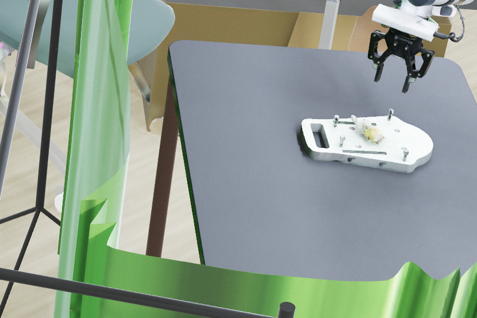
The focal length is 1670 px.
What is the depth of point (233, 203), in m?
3.293
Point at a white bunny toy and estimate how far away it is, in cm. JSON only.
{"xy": [365, 126], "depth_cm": 350.8}
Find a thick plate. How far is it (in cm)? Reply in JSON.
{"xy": [399, 145], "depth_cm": 353.2}
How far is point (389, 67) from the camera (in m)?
3.846
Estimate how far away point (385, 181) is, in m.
3.448
